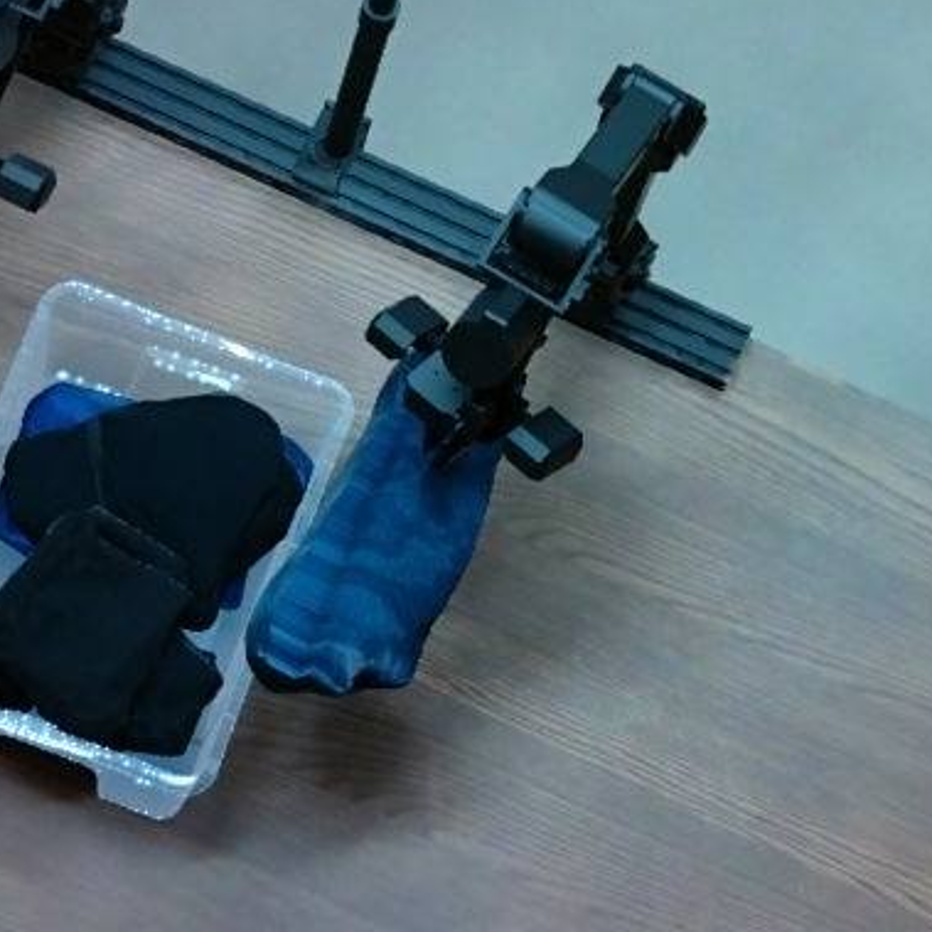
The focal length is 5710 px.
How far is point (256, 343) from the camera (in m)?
4.891
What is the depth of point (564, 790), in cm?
477.7
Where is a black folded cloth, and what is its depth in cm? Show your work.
Position in the image: (116, 591)
Opposite edges: (4, 585), (155, 668)
Size in pixels = √((155 − 4)² + (668 − 585)²) = 172 px
True size ≈ 14.0 cm
Distance from the camera = focal length × true size / size in pixels = 5710 × 14.0 / 172 = 464.8 cm
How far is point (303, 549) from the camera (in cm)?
450.4
